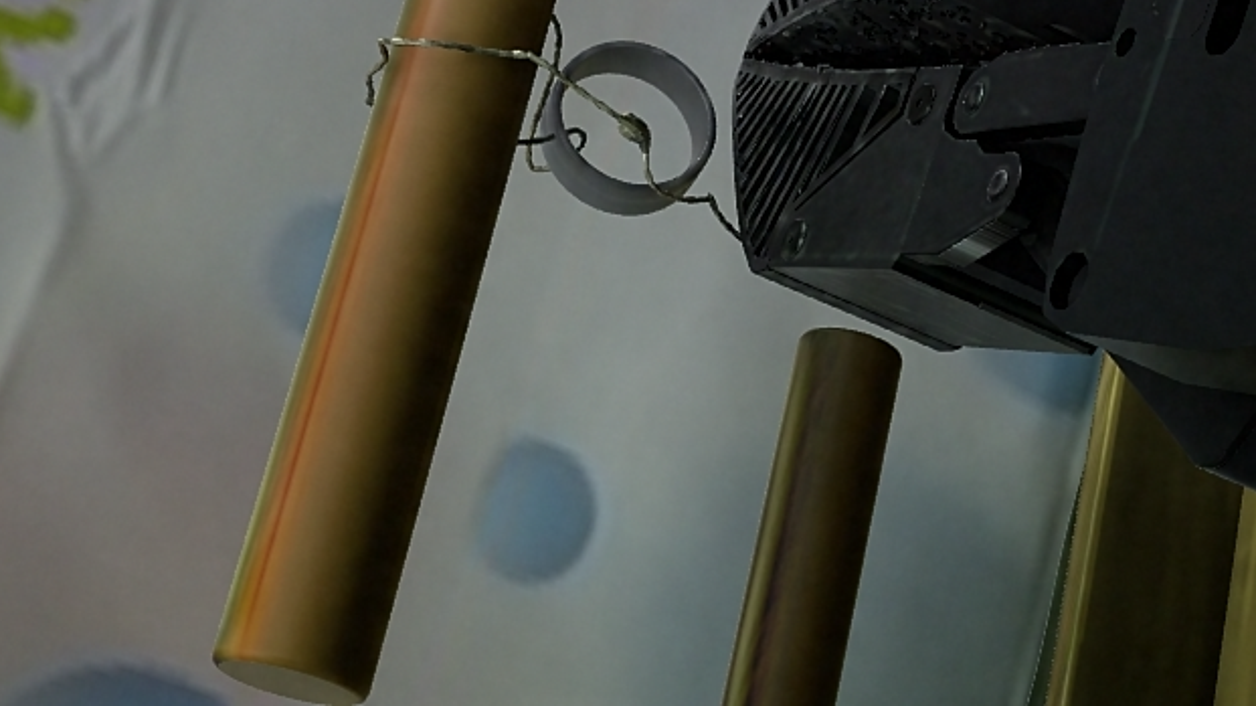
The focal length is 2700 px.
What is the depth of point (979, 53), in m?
0.33
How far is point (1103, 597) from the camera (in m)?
0.52
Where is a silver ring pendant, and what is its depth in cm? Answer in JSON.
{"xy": [607, 197], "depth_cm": 34.5}
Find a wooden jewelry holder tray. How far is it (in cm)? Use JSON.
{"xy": [405, 203], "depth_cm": 31.1}
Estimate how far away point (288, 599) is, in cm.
29.2
